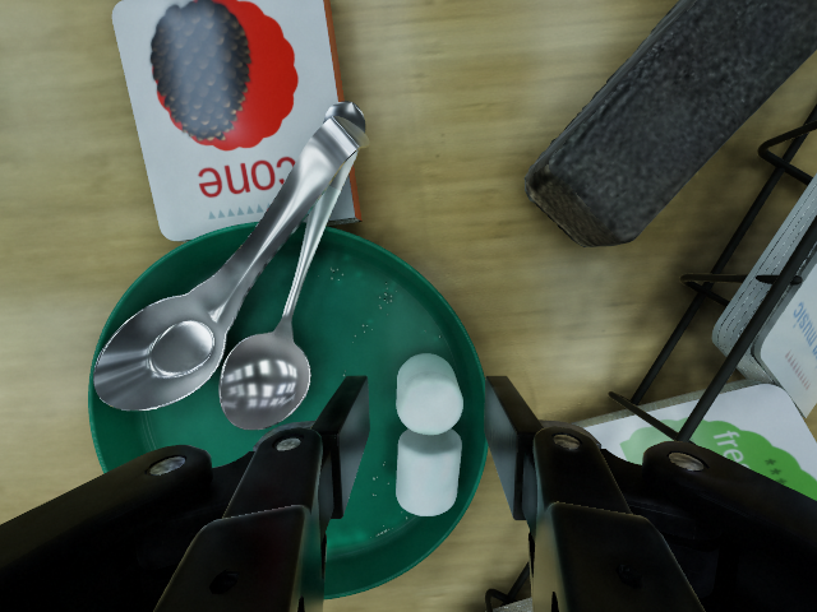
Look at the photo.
Compared with the jaws, is the dark grey block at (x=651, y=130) on the left or the right? -> Right.
What is the distance between the camera and the silver utensil at (x=142, y=356)? Answer in mm. Don't use digits. -> One hundred forty-five millimetres.
How far left or right of the fingertips is the surface at (x=517, y=97)? Answer in mm. Don't use digits. -> Right: forty-two millimetres.
